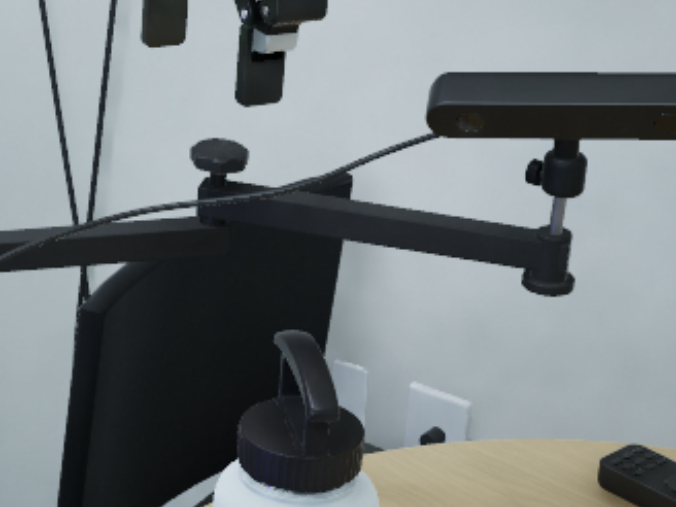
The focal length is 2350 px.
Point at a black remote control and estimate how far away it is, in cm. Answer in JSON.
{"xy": [648, 487], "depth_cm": 166.5}
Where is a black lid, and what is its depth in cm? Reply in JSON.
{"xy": [306, 413], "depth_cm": 123.8}
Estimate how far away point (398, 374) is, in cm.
231.2
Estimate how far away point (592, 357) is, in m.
2.170
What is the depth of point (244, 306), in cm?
218.9
